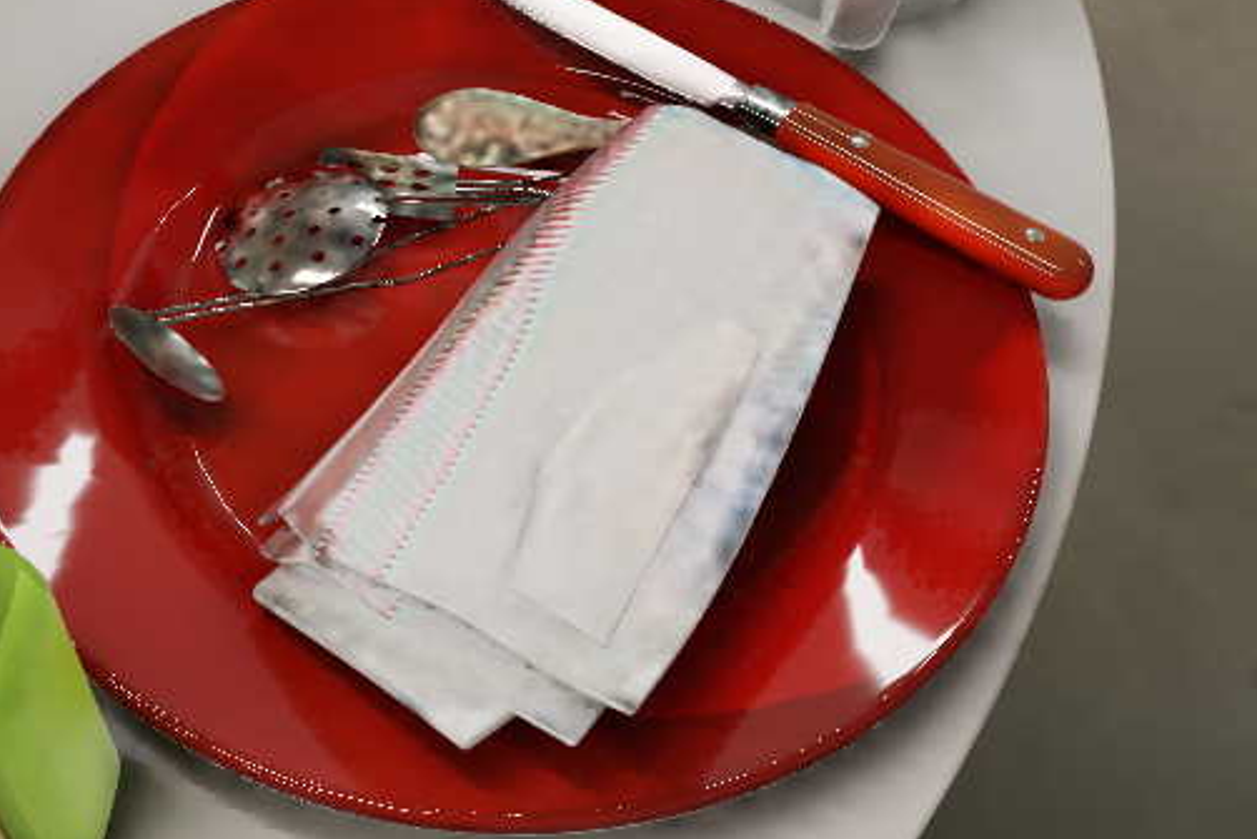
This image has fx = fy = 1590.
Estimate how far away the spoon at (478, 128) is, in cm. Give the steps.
Physical size: about 4.9 cm
Endpoints: (413, 118), (589, 147)
Size in the image = sqrt((589 - 413)^2 + (147 - 118)^2) = 178 px
Depth = focal length * physical size / size in the image = 1590 * 4.9 / 178 = 43.8 cm
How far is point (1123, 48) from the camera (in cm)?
163.0
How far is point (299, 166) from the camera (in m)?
0.43
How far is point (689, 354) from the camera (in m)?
0.35
